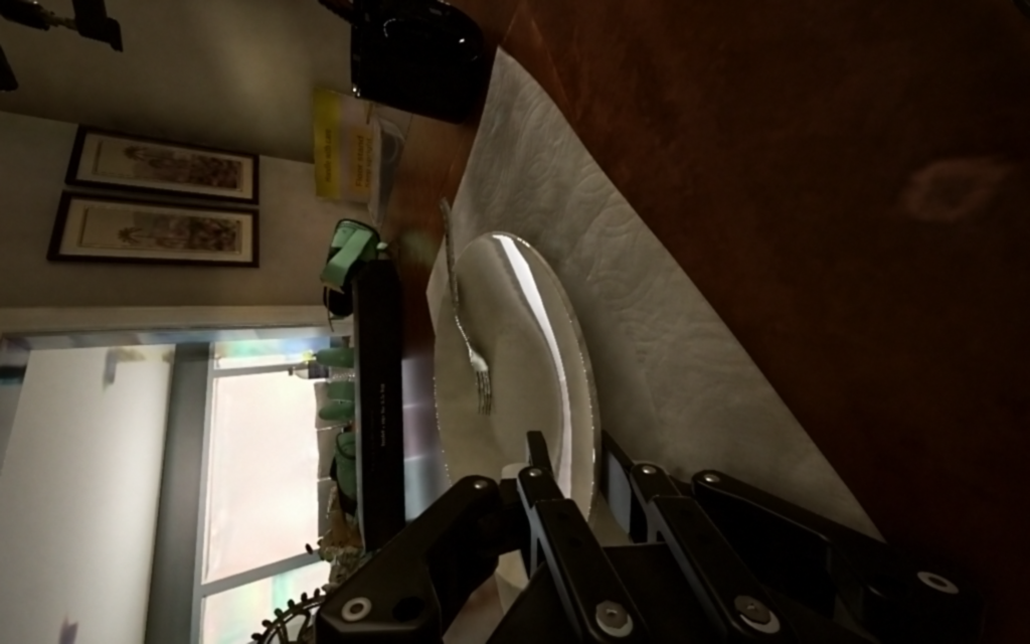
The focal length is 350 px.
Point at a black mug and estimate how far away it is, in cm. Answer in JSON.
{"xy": [435, 54], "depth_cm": 27.4}
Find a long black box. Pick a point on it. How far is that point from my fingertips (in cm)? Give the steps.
Where the fingertips would meet: pixel (565, 450), depth: about 16.3 cm
Long black box: pixel (377, 308), depth: about 57.3 cm
Ahead = object depth - fingertip depth = 57.3 - 16.3 = 41.0 cm
Right of the fingertips: about -24.6 cm
Down from the fingertips: about -8.2 cm
Distance = sqrt(ahead^2 + right^2 + down^2) = sqrt(41.0^2 + (-24.6)^2 + (-8.2)^2) = 48.5 cm
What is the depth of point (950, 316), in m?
0.084
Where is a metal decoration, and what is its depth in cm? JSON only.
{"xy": [301, 609], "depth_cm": 53.6}
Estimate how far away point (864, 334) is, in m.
0.097
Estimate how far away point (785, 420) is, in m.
0.112
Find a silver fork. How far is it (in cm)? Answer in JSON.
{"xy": [481, 368], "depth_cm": 29.1}
